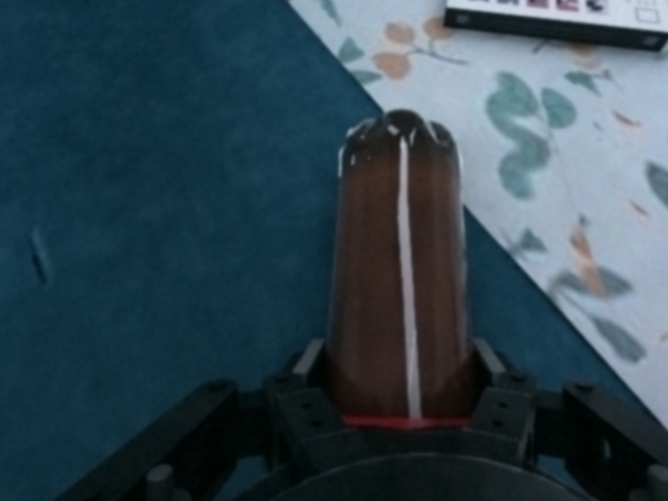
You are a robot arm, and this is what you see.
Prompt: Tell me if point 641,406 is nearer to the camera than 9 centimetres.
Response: no

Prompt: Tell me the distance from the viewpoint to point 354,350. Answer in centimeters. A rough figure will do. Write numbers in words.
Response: fifteen centimetres

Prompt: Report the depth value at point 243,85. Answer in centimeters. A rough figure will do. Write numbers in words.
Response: twenty-six centimetres

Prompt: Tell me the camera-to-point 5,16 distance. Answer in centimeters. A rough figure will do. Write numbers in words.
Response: thirty-one centimetres

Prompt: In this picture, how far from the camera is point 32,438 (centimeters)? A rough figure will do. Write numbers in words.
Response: twenty-one centimetres

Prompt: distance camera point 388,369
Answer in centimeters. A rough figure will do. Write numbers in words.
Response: fourteen centimetres

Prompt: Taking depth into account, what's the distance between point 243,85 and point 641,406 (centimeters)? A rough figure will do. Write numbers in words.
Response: twenty-seven centimetres

